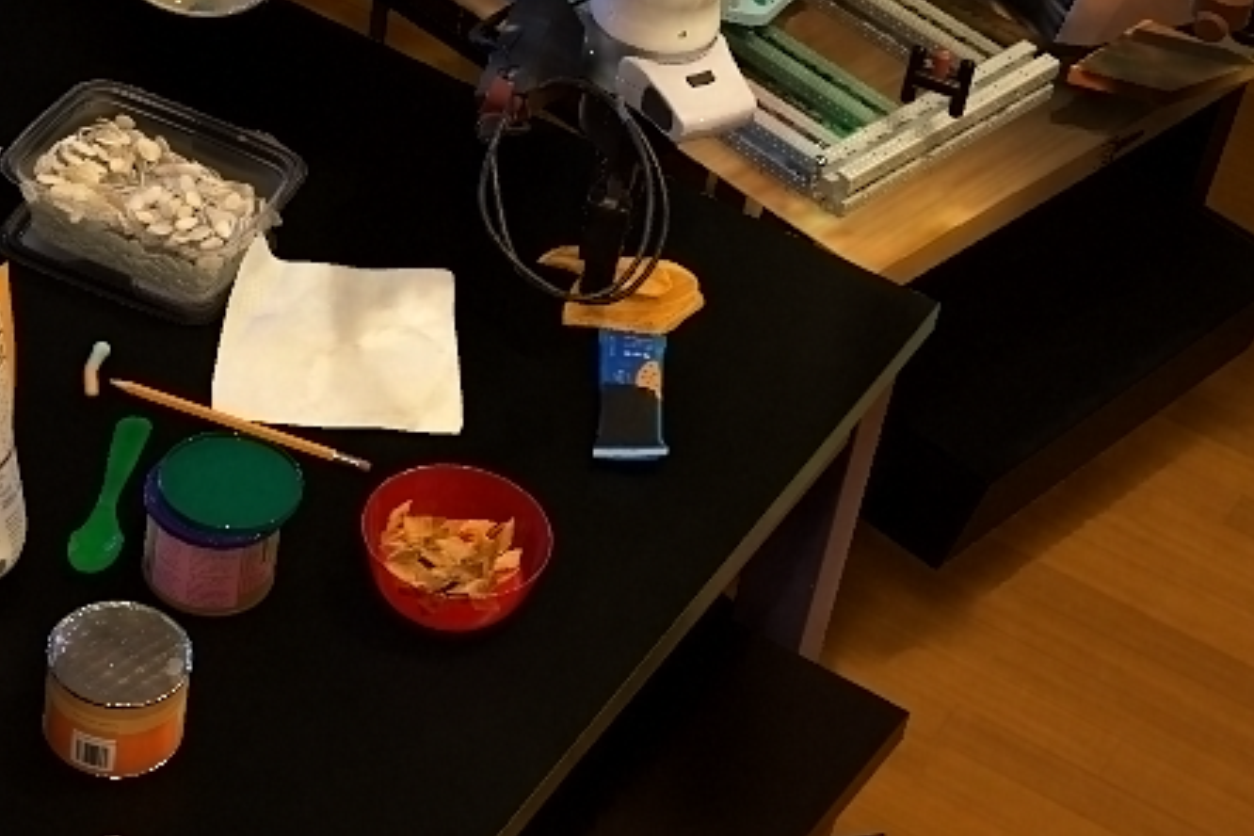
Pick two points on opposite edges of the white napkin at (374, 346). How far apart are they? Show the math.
True size ≈ 16.1 cm
Endpoints: (223, 321), (457, 360)
Size in the image = √((457 - 223)² + (360 - 321)²) = 237 px
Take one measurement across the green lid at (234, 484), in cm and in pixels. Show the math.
True size ≈ 8.8 cm
Endpoints: (158, 484), (301, 484)
Size in the image = 301 - 158 = 143 px
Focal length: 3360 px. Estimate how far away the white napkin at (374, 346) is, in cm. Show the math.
Distance from the camera = focal length × true size / size in the image = 3360 × 16.1 / 237 = 228.3 cm
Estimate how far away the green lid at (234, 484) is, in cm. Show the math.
Distance from the camera = focal length × true size / size in the image = 3360 × 8.8 / 143 = 206.8 cm
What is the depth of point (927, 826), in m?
3.00
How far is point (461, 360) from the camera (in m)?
2.29
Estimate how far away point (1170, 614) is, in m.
3.25
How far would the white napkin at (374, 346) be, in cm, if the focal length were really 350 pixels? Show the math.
Distance from the camera = focal length × true size / size in the image = 350 × 16.1 / 237 = 23.8 cm
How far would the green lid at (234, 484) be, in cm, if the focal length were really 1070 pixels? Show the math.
Distance from the camera = focal length × true size / size in the image = 1070 × 8.8 / 143 = 65.8 cm
